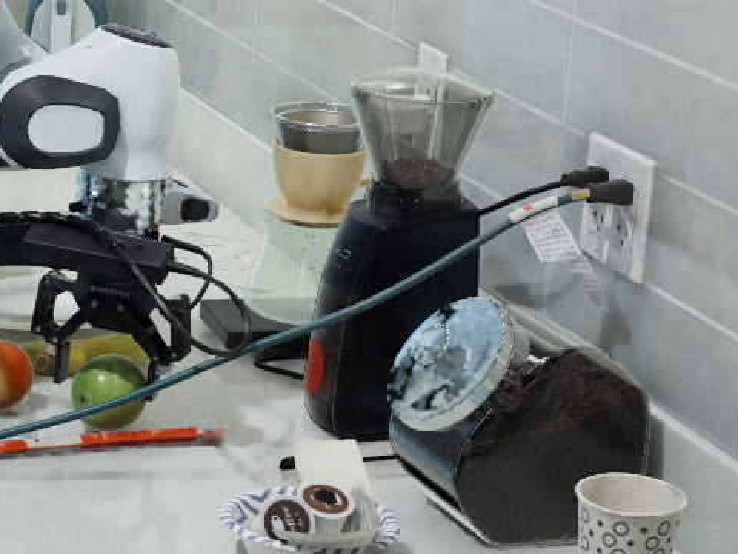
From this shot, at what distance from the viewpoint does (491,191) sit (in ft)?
8.455

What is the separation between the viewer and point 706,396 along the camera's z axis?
7.272 feet

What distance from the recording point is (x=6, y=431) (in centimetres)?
226.0

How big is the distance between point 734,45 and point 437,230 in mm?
387

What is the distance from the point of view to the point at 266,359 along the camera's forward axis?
8.669 feet

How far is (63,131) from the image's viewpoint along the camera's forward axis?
226.6cm

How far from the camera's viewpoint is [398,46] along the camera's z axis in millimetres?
2766

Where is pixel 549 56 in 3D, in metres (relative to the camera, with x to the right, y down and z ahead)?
(0.173, -0.211, 2.450)

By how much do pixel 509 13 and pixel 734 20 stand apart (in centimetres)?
41.2

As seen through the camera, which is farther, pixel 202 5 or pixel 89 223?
pixel 202 5

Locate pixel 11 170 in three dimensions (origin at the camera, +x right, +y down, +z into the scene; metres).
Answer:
(-0.464, -0.139, 3.318)

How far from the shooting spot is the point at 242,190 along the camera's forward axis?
318.1cm

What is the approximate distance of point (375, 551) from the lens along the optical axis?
2190 millimetres

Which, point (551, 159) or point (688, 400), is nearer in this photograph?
point (688, 400)

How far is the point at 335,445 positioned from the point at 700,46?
46.8 centimetres

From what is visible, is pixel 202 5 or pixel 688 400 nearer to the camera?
pixel 688 400

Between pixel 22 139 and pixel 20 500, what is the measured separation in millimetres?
318

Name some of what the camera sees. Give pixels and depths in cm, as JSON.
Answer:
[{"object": "blue cable", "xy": [335, 317], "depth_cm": 226.8}, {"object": "jar", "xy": [422, 373], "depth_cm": 221.2}, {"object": "coffee dripper", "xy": [328, 191], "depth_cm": 266.8}, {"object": "red long packet", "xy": [2, 448], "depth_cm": 233.0}]
